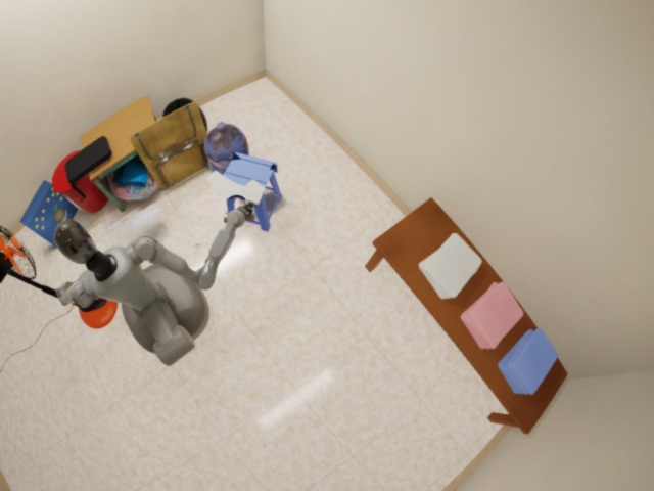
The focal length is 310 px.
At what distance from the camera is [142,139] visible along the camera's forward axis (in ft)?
5.667

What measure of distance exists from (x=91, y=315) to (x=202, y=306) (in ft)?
3.171

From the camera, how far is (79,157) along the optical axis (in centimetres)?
163.0

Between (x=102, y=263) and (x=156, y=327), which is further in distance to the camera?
(x=156, y=327)

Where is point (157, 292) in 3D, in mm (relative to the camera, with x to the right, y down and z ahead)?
(-953, 262, 1540)

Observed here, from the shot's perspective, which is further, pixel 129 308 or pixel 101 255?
pixel 129 308

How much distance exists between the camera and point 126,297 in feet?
4.220

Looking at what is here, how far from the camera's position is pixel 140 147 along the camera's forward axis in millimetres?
1765

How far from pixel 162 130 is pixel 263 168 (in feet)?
2.545

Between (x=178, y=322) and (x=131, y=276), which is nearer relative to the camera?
(x=131, y=276)

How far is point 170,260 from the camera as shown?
135.9 cm

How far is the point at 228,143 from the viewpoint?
1.993 meters

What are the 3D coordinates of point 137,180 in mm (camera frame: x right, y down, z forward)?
(-1409, -482, 1952)

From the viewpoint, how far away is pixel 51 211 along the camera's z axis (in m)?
1.783

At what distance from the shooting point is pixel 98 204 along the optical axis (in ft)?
6.753

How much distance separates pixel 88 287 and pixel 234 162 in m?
1.174

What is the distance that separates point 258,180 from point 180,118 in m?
0.741

